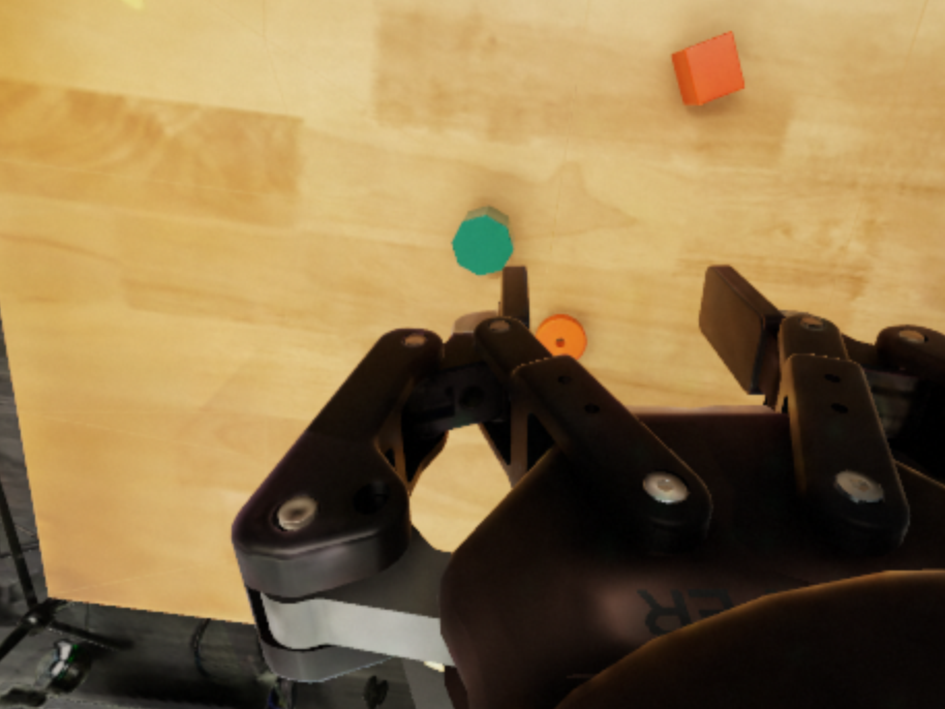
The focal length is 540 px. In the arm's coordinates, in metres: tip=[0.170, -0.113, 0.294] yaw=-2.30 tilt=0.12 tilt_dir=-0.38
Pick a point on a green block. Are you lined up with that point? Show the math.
Green block: pixel (491, 247)
Where the gripper would land: (565, 193)
Gap right in the picture ≈ -0.048 m
Gap up in the picture ≈ -0.028 m
Picture right, in the arm's axes = (cos(yaw), sin(yaw)) = (cos(-2.30), sin(-2.30)) = (-0.666, -0.746)
Picture up, in the arm's axes = (-sin(yaw), cos(yaw)) = (0.746, -0.666)
Move = gap right × picture right + gap up × picture up = -0.048 × (-0.666, -0.746) + (-0.028) × (0.746, -0.666) = (0.011, 0.054) m
New position = tip + move = (0.170, -0.113) + (0.011, 0.054) = (0.181, -0.059) m
Length of the move = √(0.011² + 0.054²) = 0.055 m
Lined up (within 0.02 m)? 0.055 ≥ 0.02, so no
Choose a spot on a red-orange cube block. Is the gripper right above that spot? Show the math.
Red-orange cube block: pixel (716, 75)
Where the gripper would land: (565, 193)
Gap right in the picture ≈ 0.083 m
Gap up in the picture ≈ 0.073 m
Picture right, in the arm's axes = (cos(yaw), sin(yaw)) = (cos(-2.30), sin(-2.30)) = (-0.666, -0.746)
Picture up, in the arm's axes = (-sin(yaw), cos(yaw)) = (0.746, -0.666)
Move = gap right × picture right + gap up × picture up = 0.083 × (-0.666, -0.746) + 0.073 × (0.746, -0.666) = (-0.001, -0.111) m
New position = tip + move = (0.170, -0.113) + (-0.001, -0.111) = (0.169, -0.224) m
Length of the move = √((-0.001)² + (-0.111)²) = 0.111 m
Lined up (within 0.02 m)? 0.111 ≥ 0.02, so no
